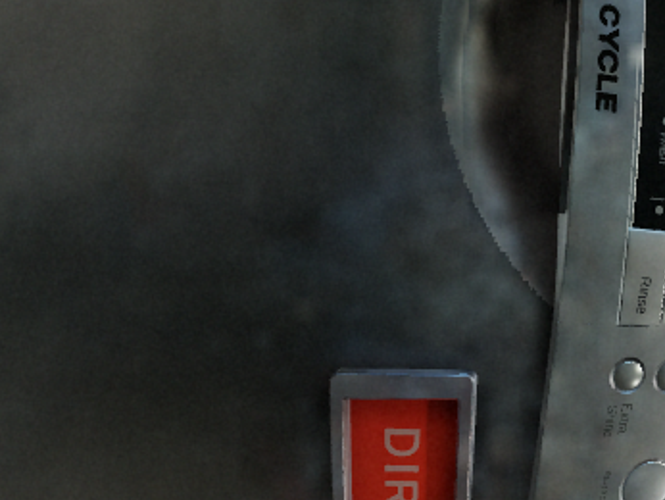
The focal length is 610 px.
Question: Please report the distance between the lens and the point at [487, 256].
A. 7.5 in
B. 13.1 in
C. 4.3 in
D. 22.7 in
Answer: A

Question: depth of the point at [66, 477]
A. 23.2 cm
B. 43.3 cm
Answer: A

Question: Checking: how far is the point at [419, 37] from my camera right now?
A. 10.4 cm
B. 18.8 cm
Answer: B

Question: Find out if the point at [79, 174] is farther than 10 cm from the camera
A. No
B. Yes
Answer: B

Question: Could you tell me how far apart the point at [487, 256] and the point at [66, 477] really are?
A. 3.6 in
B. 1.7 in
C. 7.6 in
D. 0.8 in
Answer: C

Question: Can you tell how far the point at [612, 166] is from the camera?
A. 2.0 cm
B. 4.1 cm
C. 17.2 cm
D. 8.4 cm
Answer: C

